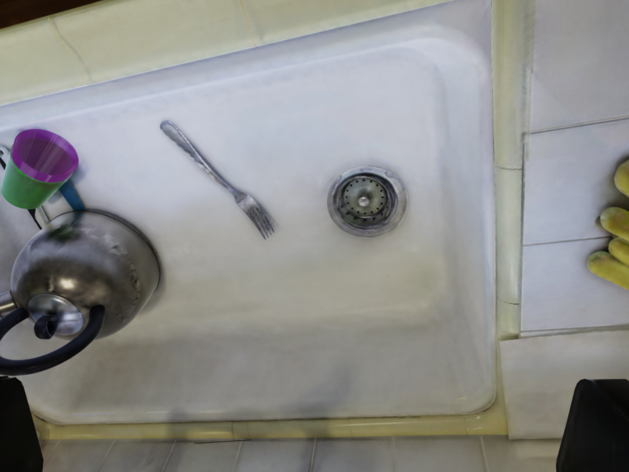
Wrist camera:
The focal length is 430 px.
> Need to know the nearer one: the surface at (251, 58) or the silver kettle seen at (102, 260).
The surface at (251, 58).
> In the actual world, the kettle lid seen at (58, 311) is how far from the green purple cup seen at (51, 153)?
227 mm.
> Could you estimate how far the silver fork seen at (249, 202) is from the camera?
624 mm.
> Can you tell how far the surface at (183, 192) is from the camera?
632 mm.
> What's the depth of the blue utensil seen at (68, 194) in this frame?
648 mm.
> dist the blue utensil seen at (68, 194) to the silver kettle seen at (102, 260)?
133 mm.
